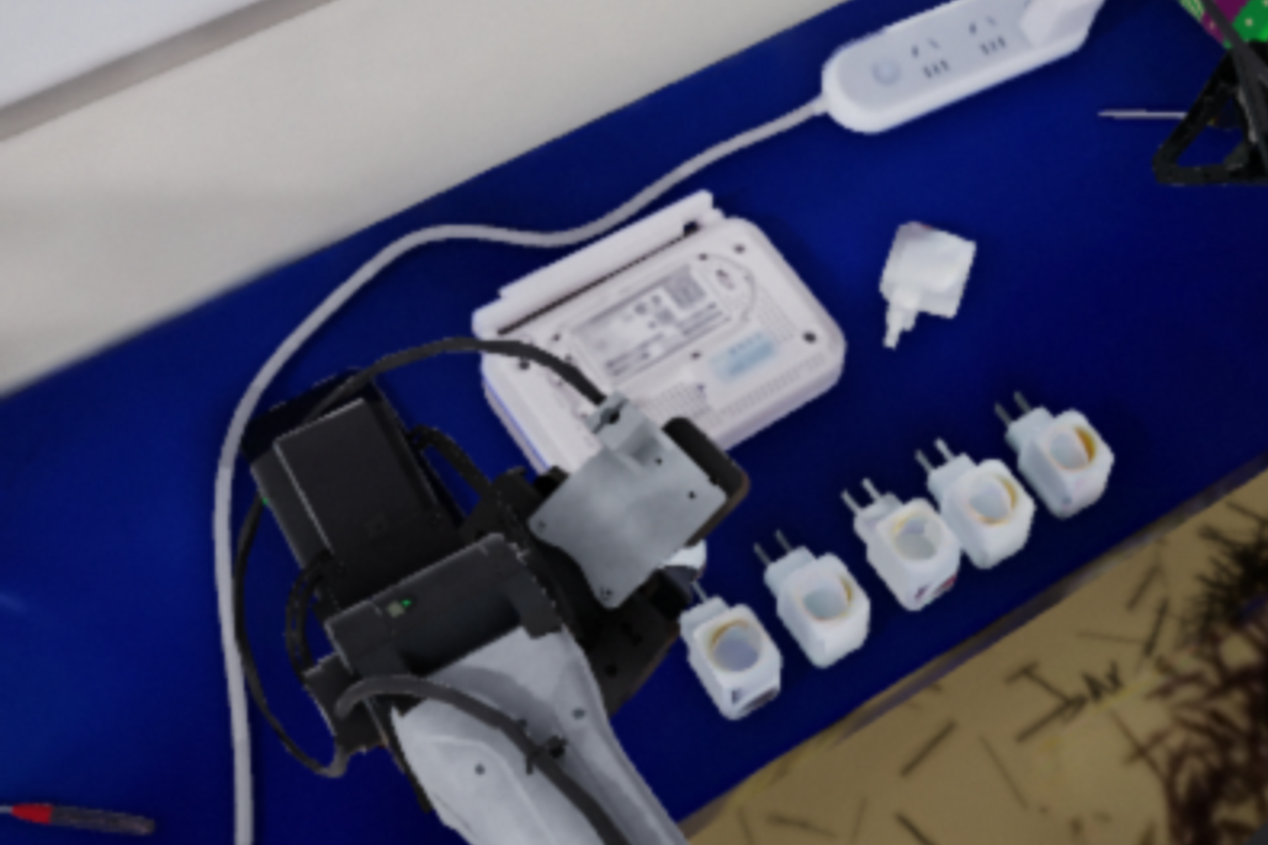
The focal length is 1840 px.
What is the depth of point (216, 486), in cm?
98.8
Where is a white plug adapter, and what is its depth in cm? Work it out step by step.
Location: (1057, 467)
Edge pixels: (1014, 393), (1095, 501)
Apparent size = √((1095 − 1014)² + (501 − 393)²) = 135 px
True size ≈ 7.7 cm
Distance from the camera = focal length × true size / apparent size = 1840 × 7.7 / 135 = 104.9 cm
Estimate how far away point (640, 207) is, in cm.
111.2
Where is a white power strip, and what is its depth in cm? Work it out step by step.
Location: (961, 65)
Edge pixels: (927, 12), (962, 99)
Apparent size = √((962 − 927)² + (99 − 12)²) = 94 px
True size ≈ 6.0 cm
Distance from the camera = focal length × true size / apparent size = 1840 × 6.0 / 94 = 117.4 cm
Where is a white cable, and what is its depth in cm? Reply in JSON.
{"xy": [223, 467], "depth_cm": 99.0}
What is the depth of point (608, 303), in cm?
103.5
